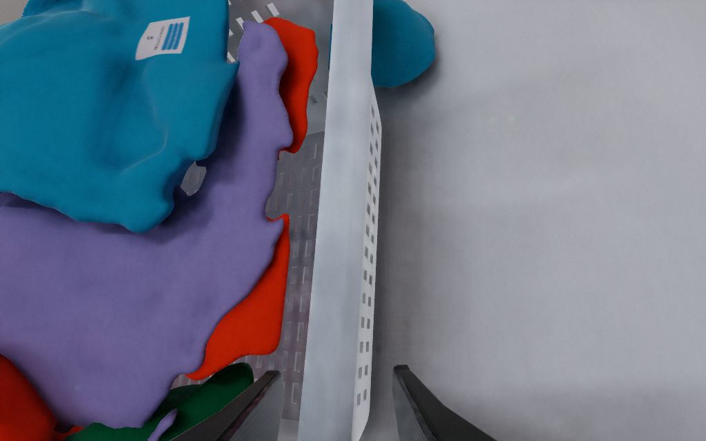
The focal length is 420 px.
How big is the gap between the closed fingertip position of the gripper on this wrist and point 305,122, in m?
0.091

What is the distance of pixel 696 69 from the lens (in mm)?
175

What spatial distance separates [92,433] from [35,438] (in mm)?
15

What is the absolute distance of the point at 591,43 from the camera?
7.89 inches

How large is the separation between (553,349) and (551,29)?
0.507 ft

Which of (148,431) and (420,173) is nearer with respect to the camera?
(148,431)

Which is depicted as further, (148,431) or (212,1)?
(212,1)

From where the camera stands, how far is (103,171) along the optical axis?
0.510 ft

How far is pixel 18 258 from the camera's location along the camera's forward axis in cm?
16.7

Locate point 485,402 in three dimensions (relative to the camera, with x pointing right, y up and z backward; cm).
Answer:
(5.6, -7.7, -17.9)

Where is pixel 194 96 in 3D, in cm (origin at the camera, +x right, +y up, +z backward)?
(-5.4, 4.2, -14.5)

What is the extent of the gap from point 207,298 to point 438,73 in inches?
6.91

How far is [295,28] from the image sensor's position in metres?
0.192

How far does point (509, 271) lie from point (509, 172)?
0.048 metres

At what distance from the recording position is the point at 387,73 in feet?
0.716

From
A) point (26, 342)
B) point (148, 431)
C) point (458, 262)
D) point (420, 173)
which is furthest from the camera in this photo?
point (420, 173)

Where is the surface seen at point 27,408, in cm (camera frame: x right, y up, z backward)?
(-10.8, -6.3, -14.2)

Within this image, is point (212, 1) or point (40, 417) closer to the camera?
point (40, 417)

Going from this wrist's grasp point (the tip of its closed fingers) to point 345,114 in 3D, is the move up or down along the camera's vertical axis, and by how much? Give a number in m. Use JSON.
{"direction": "up", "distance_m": 0.078}

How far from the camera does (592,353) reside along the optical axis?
0.165m

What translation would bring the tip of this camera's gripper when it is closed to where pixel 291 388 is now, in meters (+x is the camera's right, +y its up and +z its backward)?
(-0.026, -0.042, -0.085)

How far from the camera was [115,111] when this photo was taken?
16.6cm

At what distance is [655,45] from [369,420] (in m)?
0.213

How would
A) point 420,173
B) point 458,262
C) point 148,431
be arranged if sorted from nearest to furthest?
point 148,431 → point 458,262 → point 420,173

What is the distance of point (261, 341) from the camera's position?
0.429ft

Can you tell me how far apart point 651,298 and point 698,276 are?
1.7 centimetres

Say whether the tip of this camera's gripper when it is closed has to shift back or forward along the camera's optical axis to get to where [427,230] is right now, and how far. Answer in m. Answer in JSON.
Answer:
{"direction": "forward", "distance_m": 0.077}
